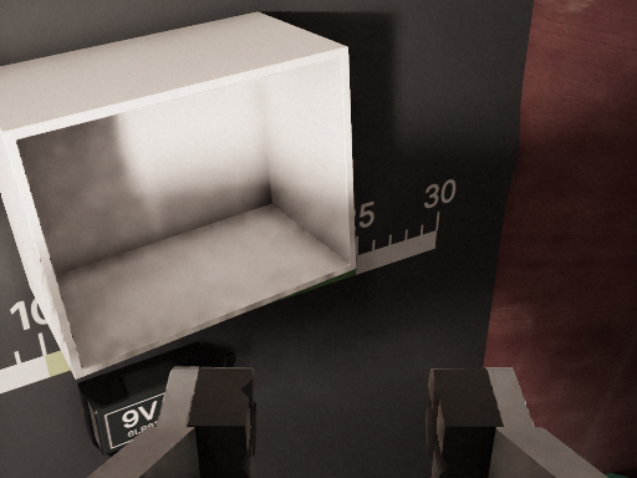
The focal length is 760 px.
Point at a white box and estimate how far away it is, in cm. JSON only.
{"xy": [106, 172], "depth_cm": 28.1}
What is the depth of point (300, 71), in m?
0.267
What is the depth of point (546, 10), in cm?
37.0
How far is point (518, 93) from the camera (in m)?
0.381
